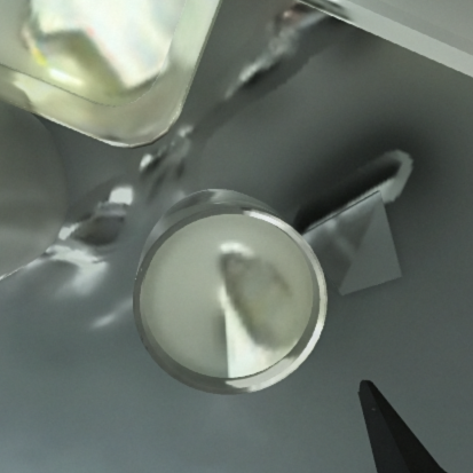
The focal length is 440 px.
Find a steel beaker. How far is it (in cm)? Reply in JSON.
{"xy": [233, 282], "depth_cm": 20.1}
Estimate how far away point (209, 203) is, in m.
0.201
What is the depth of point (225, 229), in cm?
19.7
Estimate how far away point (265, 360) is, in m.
0.208
